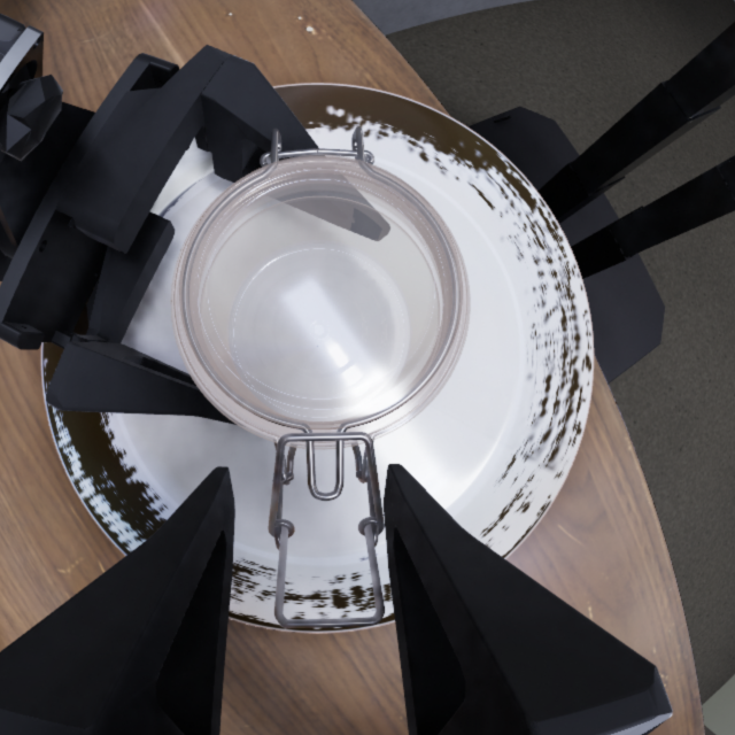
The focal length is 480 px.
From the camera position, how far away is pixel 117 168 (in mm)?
117

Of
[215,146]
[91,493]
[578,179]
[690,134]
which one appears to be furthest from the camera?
[690,134]

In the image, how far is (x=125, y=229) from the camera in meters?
0.12

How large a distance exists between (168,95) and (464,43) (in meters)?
1.43

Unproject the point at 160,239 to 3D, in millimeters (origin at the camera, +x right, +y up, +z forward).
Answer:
(-77, 50, 165)

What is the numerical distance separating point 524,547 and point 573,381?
0.09m

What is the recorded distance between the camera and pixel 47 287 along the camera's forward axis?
0.13m

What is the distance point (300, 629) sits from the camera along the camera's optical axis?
0.19 metres

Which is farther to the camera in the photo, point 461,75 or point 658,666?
point 461,75

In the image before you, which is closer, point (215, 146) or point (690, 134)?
point (215, 146)

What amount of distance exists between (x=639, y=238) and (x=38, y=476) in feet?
2.06

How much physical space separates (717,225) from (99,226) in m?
1.74

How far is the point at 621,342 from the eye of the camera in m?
0.92

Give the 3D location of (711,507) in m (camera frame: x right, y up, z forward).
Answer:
(1.093, -0.406, 1.193)

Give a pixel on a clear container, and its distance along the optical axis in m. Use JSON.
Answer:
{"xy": [360, 327], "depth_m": 0.112}

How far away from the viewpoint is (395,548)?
99 millimetres

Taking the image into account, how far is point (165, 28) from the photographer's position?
22.1cm

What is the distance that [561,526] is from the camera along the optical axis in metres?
0.23
